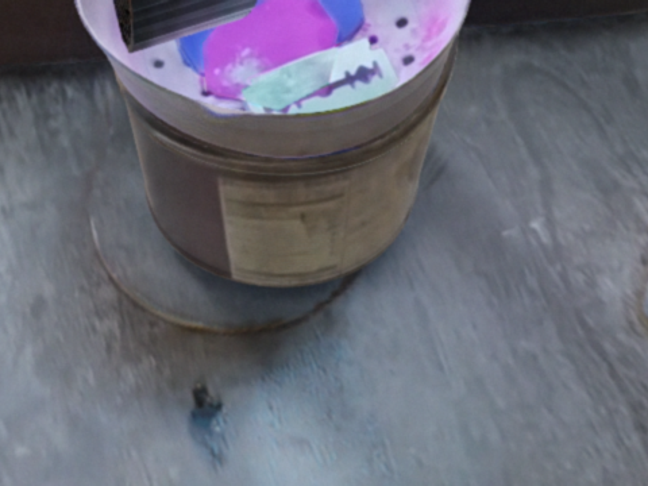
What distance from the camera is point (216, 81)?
257mm

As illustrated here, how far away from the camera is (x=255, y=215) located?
0.844 feet

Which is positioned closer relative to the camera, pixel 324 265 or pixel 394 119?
pixel 394 119

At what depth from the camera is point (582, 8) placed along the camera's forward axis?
354 mm

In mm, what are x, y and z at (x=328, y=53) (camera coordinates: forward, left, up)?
(259, -1, 54)

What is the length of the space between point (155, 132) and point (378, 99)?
64 millimetres

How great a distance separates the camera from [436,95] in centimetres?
24.9

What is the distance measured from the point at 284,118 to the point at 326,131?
15mm

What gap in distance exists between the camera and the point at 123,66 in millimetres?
218

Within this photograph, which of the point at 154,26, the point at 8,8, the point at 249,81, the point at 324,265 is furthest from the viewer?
the point at 8,8

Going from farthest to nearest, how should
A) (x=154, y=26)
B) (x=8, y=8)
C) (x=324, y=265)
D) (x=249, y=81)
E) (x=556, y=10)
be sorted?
(x=556, y=10)
(x=8, y=8)
(x=324, y=265)
(x=249, y=81)
(x=154, y=26)

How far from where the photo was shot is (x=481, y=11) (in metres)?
0.348

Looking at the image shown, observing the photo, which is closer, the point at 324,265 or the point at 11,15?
the point at 324,265

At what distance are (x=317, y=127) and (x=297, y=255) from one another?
0.070 meters

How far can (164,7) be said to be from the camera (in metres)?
0.167

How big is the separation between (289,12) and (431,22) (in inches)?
1.65

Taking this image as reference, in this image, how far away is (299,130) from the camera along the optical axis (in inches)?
8.61

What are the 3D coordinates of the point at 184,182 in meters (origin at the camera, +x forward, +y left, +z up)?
(0.257, 0.040, 0.017)

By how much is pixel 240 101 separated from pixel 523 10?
0.147 meters

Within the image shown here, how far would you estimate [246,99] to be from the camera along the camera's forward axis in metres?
0.252

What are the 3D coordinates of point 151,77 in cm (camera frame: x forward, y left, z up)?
(25.8, 4.9, 4.7)

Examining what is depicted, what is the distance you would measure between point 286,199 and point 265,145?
0.025 metres
